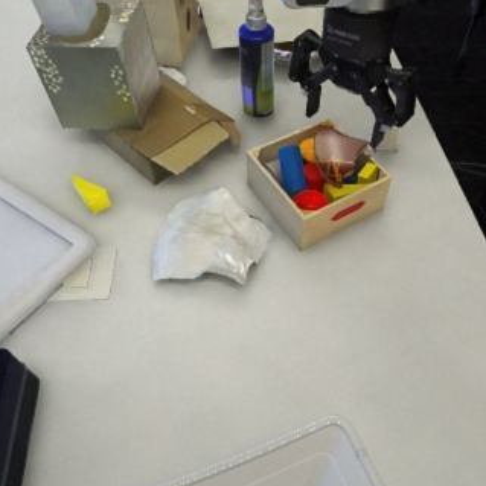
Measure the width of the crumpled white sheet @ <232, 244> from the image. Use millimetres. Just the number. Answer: 138
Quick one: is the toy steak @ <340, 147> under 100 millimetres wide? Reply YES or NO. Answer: YES.
